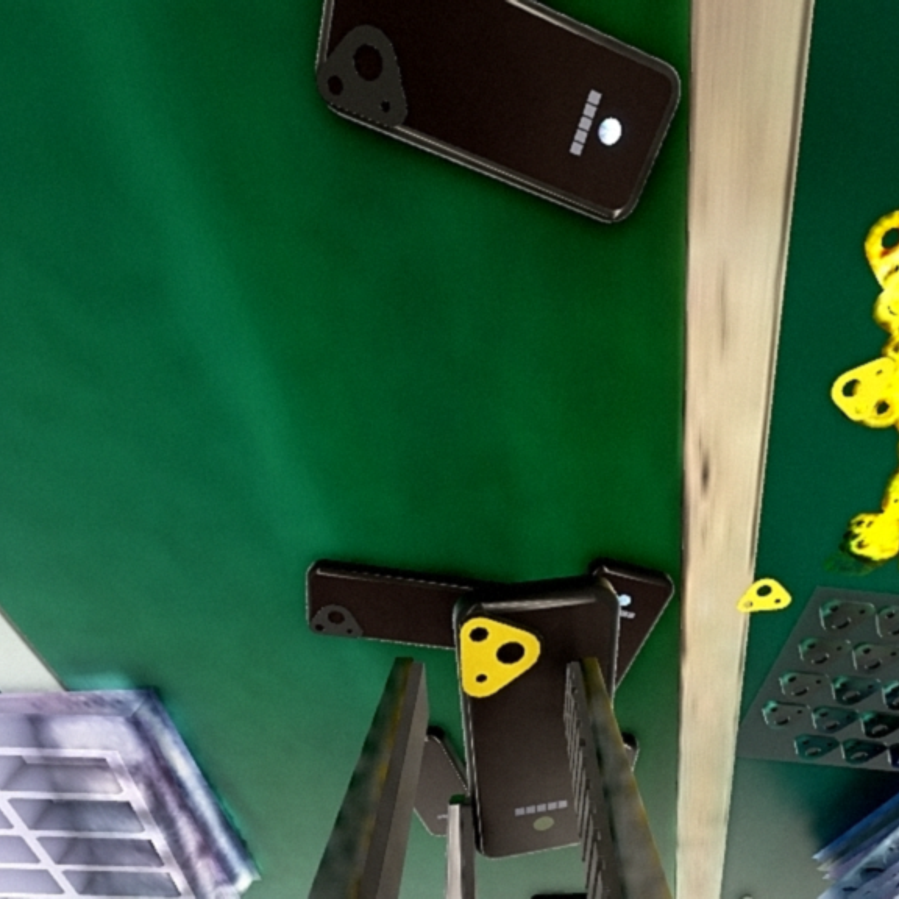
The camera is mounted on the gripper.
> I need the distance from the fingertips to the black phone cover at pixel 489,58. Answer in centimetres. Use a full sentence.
From the fingertips, the distance to the black phone cover at pixel 489,58 comes to 18.8cm.
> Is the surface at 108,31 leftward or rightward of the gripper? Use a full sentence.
To line up with the surface at 108,31, the gripper must shift left.
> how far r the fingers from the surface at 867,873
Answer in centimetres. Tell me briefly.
The surface at 867,873 sits 36.8cm from the gripper's fingertips.
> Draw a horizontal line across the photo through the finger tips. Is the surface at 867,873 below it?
Yes.
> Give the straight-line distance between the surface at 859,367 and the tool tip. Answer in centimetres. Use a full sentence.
The straight-line distance between the gripper tips and the surface at 859,367 is 19.2cm.
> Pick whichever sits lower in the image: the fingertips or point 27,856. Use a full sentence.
In the image, point 27,856 appears lower than the fingertips.
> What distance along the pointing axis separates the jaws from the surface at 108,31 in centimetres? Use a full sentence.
In the pointing direction, the distance still to close between the jaws and the surface at 108,31 is 10.3cm.
